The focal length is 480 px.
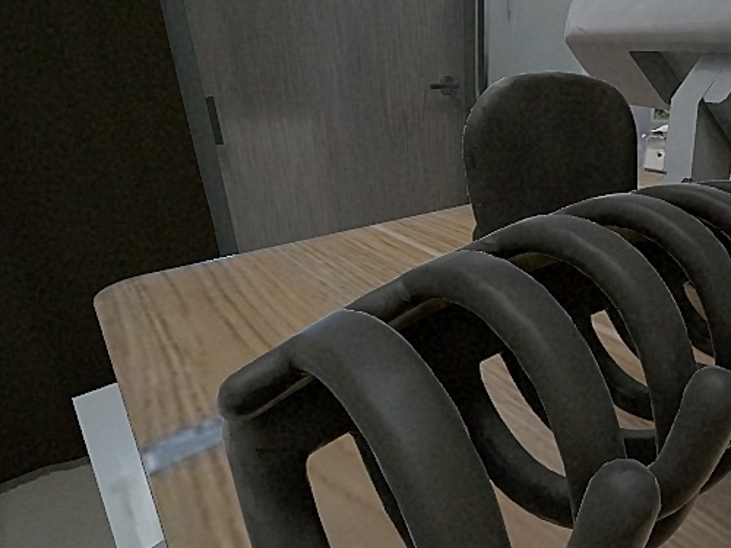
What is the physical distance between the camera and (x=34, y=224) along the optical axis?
1.343m

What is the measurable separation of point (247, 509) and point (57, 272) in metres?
1.517

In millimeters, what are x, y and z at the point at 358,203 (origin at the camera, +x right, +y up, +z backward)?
(25, 253, -1818)

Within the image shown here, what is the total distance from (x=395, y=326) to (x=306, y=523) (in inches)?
0.77

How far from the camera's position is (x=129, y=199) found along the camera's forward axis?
141.2 centimetres

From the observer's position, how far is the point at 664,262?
7.6 cm

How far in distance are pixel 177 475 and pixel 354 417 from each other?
19.2cm

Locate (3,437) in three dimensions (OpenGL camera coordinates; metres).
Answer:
(-0.847, -0.417, -1.456)

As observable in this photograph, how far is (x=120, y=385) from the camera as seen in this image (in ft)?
0.869

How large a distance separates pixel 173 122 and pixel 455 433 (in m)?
1.507

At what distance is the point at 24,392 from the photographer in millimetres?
1438

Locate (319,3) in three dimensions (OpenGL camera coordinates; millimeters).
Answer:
(-94, 822, -1555)

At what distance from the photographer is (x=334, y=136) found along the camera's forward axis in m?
1.700

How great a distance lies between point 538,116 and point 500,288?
0.134 feet

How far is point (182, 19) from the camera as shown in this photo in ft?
4.636

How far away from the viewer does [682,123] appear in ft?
0.303

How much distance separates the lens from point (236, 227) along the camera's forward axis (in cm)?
164.5
